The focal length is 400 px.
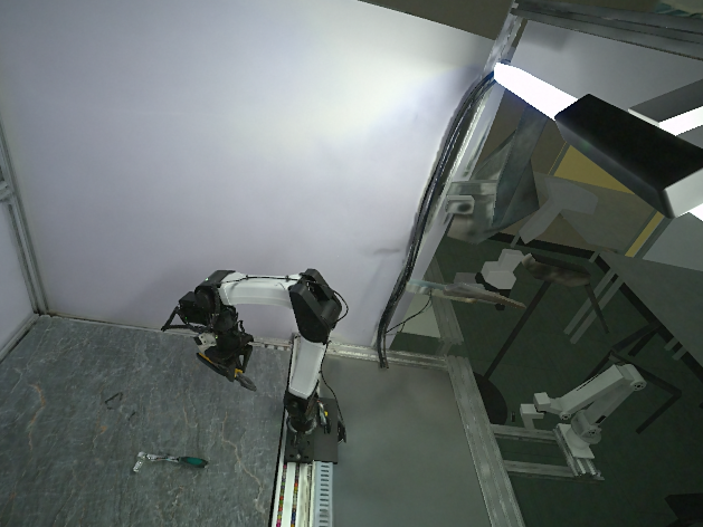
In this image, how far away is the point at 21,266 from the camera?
3.527 feet

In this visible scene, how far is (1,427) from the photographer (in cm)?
88.5

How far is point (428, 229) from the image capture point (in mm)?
1063

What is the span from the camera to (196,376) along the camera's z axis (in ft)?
3.59

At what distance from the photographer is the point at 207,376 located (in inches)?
43.38

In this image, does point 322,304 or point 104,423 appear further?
point 104,423

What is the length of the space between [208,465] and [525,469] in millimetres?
824

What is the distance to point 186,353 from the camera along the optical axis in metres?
1.15

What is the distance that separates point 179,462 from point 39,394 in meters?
0.39

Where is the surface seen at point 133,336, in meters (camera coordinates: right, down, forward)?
(-0.620, 0.208, 1.153)

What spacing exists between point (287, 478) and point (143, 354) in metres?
0.52

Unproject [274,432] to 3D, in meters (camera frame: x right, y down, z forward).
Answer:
(-0.193, 0.425, 1.016)

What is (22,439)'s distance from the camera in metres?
0.88

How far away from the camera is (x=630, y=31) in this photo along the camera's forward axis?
0.46 m

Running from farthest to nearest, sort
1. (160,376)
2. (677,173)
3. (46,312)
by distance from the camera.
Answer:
1. (46,312)
2. (160,376)
3. (677,173)

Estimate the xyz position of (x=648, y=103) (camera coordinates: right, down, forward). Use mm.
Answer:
(234, -126, 316)

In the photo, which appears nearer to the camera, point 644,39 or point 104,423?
point 644,39

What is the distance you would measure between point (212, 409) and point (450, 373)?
0.74m

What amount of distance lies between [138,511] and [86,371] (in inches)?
15.72

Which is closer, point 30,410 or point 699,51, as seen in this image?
point 699,51

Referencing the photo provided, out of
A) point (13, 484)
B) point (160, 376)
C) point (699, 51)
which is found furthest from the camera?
point (160, 376)

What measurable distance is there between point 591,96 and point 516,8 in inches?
21.20

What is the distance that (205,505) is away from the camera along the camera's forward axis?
2.799 ft
